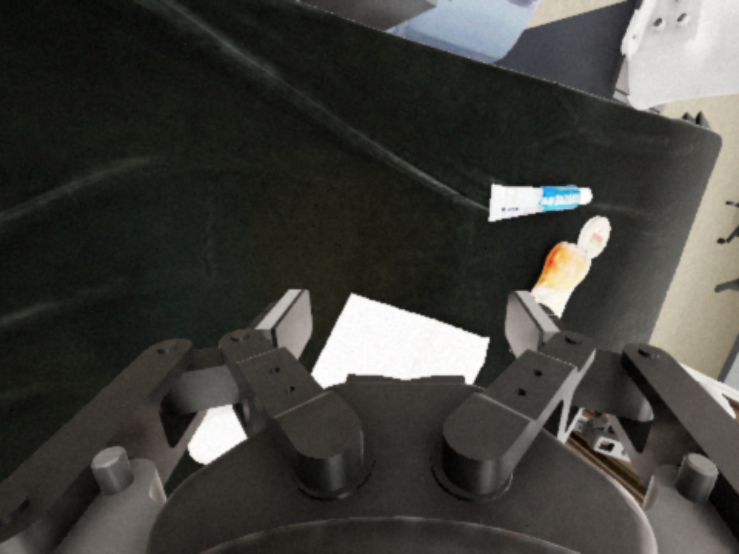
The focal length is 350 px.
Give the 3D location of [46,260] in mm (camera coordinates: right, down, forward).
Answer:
(-247, -12, 304)

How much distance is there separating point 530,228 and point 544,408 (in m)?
0.530

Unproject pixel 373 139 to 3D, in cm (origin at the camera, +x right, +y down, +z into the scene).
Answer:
(0.8, -14.8, 37.6)

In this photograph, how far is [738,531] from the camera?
0.166 feet

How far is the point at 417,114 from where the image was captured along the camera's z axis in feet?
1.273

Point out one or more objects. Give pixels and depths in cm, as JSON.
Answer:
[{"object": "drink bottle", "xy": [575, 263], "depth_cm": 52.0}]

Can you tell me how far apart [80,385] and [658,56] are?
806 mm

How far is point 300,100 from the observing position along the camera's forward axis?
33.5 cm

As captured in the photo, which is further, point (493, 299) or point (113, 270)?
point (493, 299)

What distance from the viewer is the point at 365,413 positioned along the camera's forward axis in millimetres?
78

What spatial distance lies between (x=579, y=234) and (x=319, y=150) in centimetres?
50.1

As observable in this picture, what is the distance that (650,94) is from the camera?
0.504 m

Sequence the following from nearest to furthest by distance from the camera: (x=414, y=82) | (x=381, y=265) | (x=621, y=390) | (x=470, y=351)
(x=621, y=390) < (x=414, y=82) < (x=381, y=265) < (x=470, y=351)

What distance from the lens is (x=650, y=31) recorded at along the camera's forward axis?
18.57 inches

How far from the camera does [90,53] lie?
272mm

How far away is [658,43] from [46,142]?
721 millimetres

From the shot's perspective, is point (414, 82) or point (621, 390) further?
point (414, 82)

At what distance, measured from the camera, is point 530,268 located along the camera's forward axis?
56.7 cm
